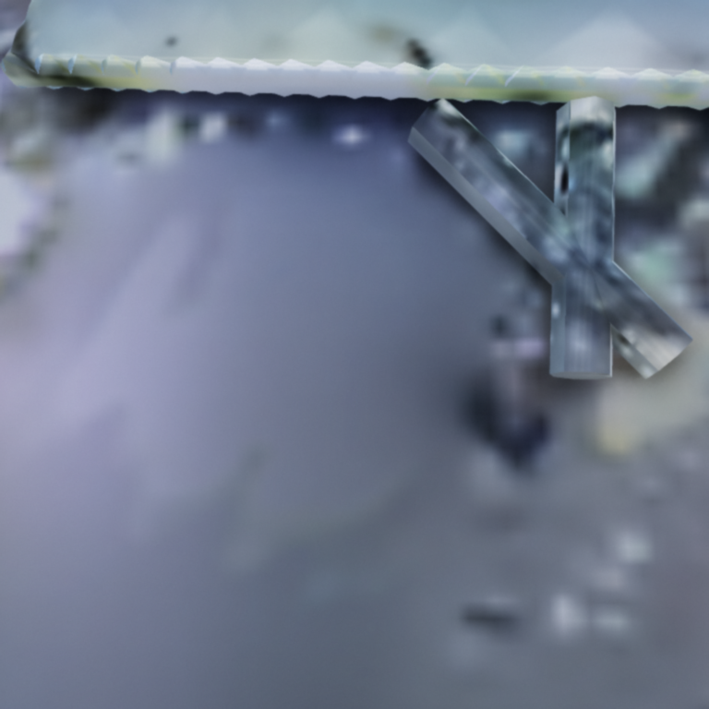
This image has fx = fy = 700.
Range to the crossed grey bars seen at column 573, row 263? Answer in cm. Reply in plain English.
13.4 centimetres from the camera.

The point at column 493, row 55 — depth? Answer in cm. Reply in plain English.
Estimated at 13.9 centimetres.

Can you measure the point at column 398, row 29 to the crossed grey bars seen at column 573, row 263? Answer in cm. Reply in plain English.
About 6.0 centimetres.

does the camera sit more than 30 centimetres from the point at column 418, row 140
Nope.

